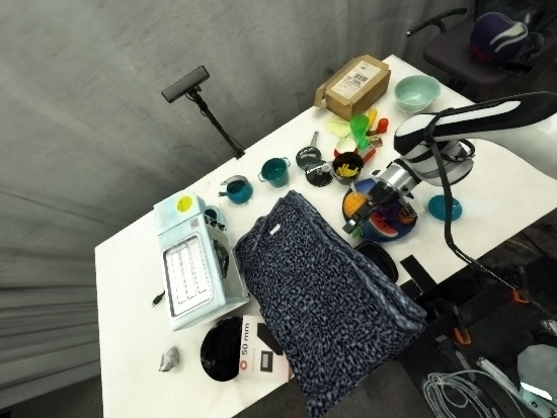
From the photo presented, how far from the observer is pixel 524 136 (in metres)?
0.25

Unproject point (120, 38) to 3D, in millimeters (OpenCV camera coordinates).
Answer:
(-523, -572, 670)

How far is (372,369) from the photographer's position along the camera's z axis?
18.30 inches

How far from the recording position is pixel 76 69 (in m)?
0.70

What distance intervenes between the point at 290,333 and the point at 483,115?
0.65m

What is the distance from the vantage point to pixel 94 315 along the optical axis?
5.019 feet

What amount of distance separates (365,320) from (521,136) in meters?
0.44

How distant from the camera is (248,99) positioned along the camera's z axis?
41.54 inches

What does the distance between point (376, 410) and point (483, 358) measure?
0.91 m

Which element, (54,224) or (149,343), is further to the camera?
(54,224)

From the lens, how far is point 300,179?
2.884 ft

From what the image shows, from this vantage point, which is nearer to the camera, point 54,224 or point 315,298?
point 315,298

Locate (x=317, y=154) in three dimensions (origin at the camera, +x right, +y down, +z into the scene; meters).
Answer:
(0.178, -0.244, 0.861)

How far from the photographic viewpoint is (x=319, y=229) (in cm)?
60.6

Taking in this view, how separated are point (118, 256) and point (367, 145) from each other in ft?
4.17

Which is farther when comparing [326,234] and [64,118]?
[64,118]

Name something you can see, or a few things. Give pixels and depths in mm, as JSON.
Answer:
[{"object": "brown cardboard box", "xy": [344, 91], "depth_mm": 834}, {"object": "dark blue blanket", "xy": [320, 286], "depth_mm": 568}, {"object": "teal kettle", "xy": [233, 191], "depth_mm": 959}, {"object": "light blue toaster oven", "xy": [205, 222], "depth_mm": 708}]

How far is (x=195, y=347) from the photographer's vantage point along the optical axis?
0.77m
